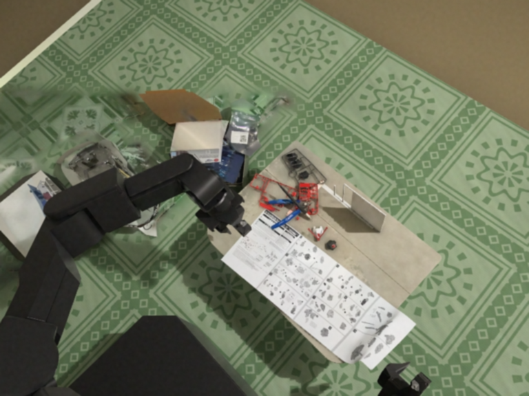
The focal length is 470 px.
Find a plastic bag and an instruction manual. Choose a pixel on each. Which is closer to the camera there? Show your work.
Plastic bag: pixel (245, 118), depth ≈ 157.5 cm
Instruction manual: pixel (314, 274), depth ≈ 119.7 cm
Comparison: 119.7 < 157.5
Closer: instruction manual
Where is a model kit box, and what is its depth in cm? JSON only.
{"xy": [208, 150], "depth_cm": 140.0}
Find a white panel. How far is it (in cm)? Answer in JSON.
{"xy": [366, 212], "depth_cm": 118.7}
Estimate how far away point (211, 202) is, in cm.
101.4
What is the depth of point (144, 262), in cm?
151.7
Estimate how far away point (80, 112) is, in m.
1.782
